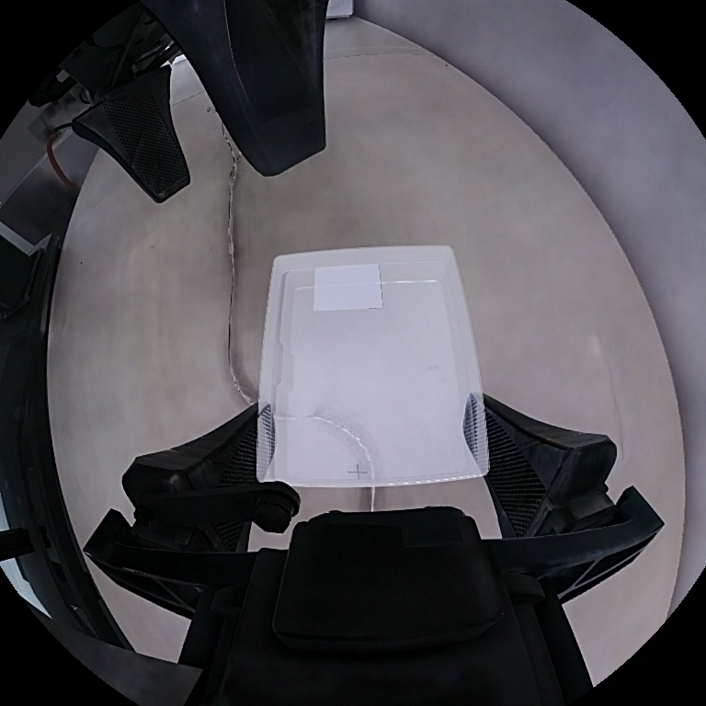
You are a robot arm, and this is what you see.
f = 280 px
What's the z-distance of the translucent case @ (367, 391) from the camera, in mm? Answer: 108mm
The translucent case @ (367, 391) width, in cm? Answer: 9.0cm
